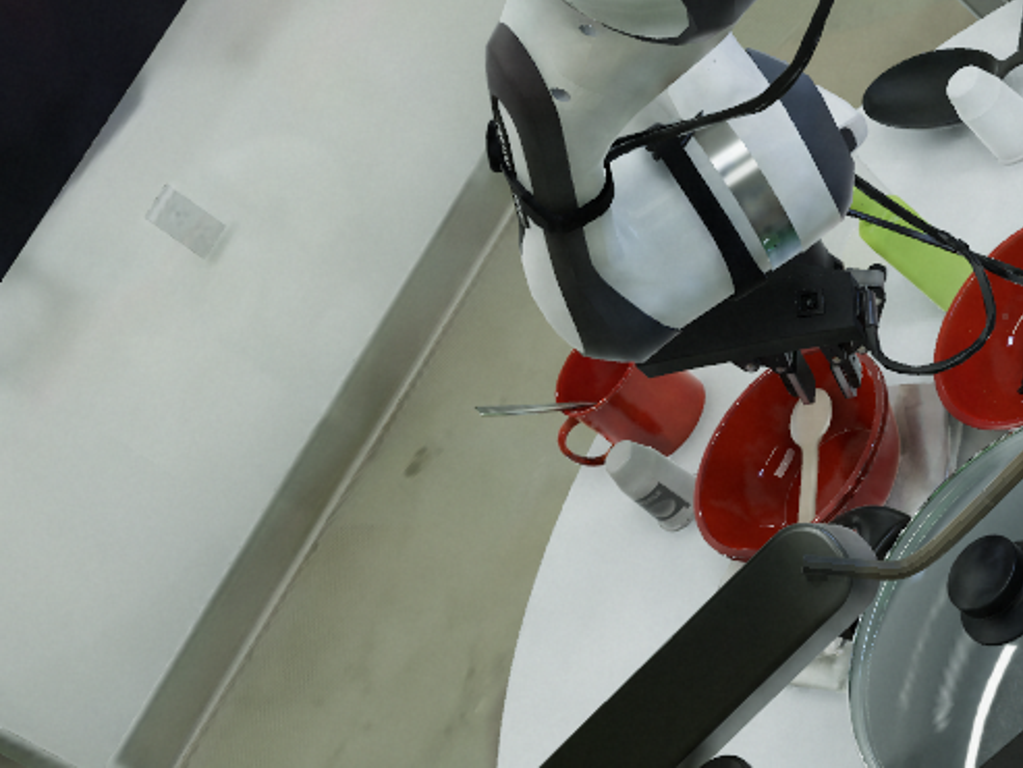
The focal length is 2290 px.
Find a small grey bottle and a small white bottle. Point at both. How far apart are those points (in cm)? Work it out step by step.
Small grey bottle: pixel (646, 468), depth ~ 162.1 cm
Small white bottle: pixel (1019, 123), depth ~ 159.4 cm
Difference across the image ~ 35.6 cm
Depth difference = 162.1 - 159.4 = 2.7 cm
Total distance = sqrt(difference across the image**2 + depth difference**2) = sqrt(35.6**2 + 2.7**2) = 35.7 cm
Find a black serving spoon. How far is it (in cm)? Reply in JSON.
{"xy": [901, 90], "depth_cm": 171.5}
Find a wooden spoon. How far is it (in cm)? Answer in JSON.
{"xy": [808, 424], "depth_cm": 155.1}
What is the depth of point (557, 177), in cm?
106.6
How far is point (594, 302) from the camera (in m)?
1.16
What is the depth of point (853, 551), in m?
0.69
